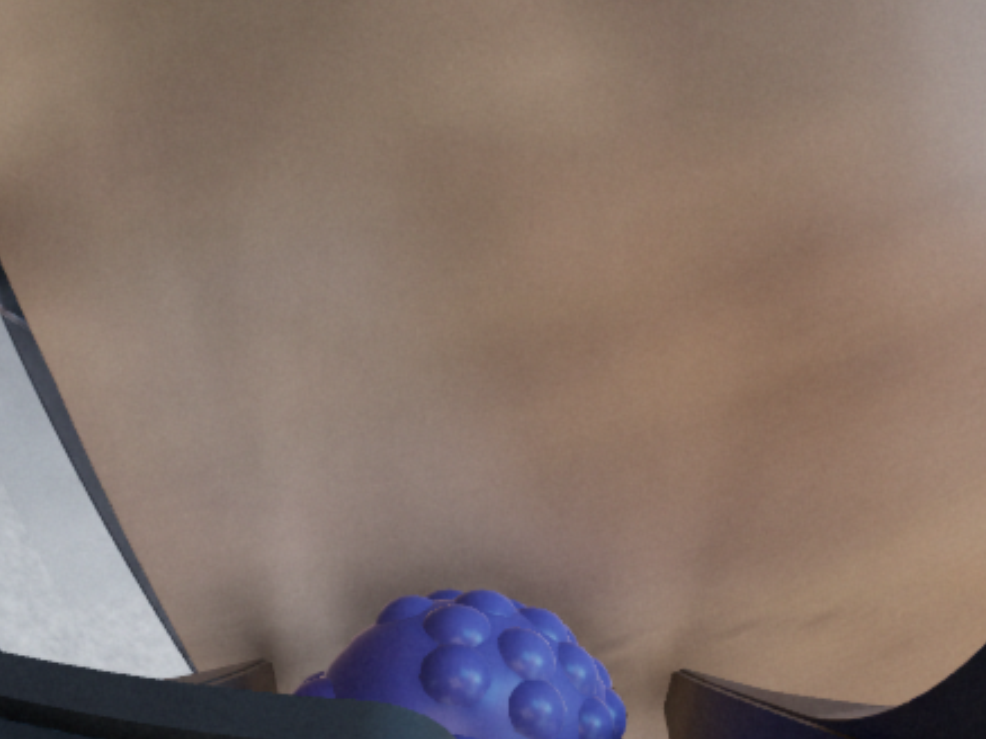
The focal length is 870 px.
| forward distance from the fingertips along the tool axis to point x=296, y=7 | 2.3 centimetres |
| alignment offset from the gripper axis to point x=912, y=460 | right by 8.0 centimetres; up by 4.2 centimetres |
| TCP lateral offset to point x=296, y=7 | left by 2.6 centimetres |
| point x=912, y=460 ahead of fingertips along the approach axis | 1.1 centimetres |
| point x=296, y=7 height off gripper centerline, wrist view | up by 11.7 centimetres |
